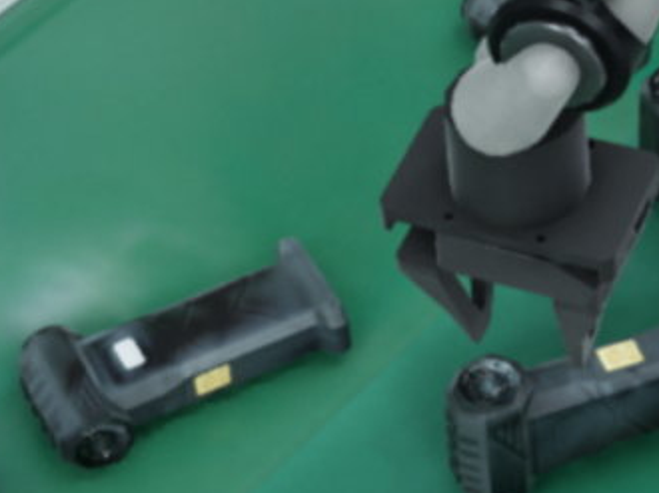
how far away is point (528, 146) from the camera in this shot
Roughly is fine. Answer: Around 1.1 m.
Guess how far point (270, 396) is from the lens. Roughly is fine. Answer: Close to 1.4 m.
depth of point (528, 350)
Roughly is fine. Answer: Maybe 1.4 m.
